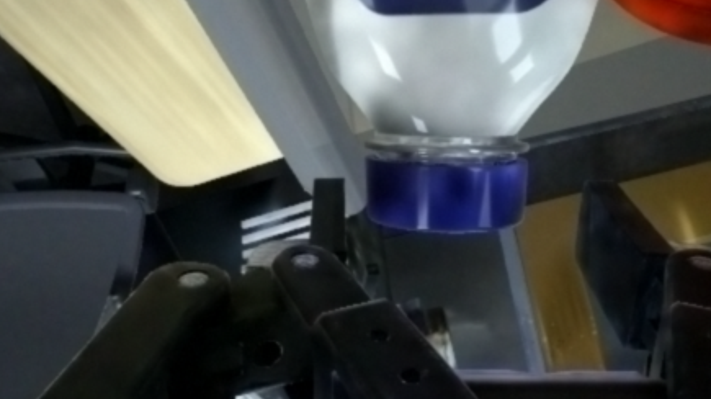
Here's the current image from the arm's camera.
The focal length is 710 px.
Estimate the left/right move needed to align the gripper with the point at 149,165.
left: 5.3 in
From the wrist camera view, how far is the point at 206,49 from the fingertips?
7.3 in
Left/right offset of the point at 146,139 with respect to the end effector?
left: 5.2 in
Along the gripper's forward direction, how far do the fingertips have left to the point at 149,165?
7.9 in
